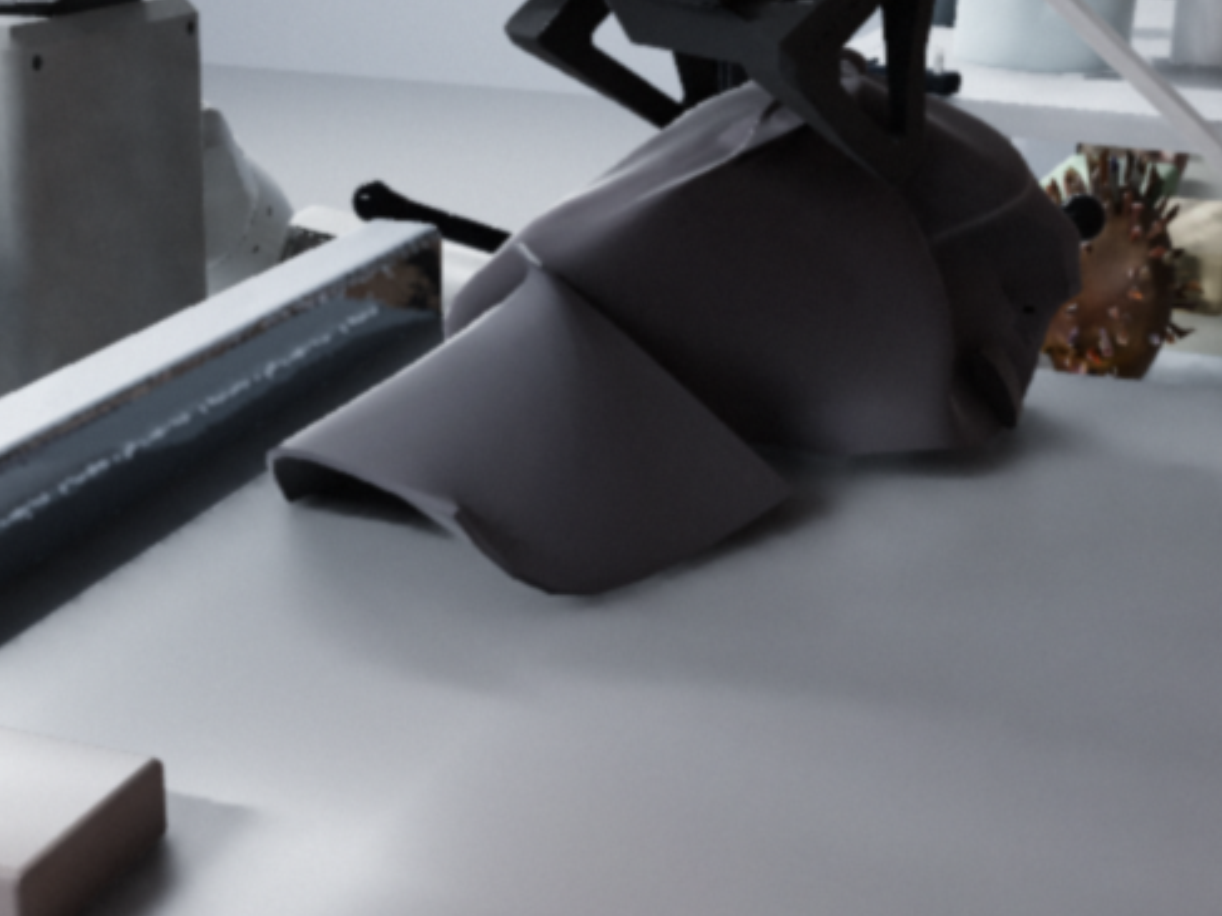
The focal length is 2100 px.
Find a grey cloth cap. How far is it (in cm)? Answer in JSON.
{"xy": [560, 445], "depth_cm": 58.3}
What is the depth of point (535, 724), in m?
0.501
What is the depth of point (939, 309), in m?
0.662
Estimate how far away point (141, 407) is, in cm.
65.0
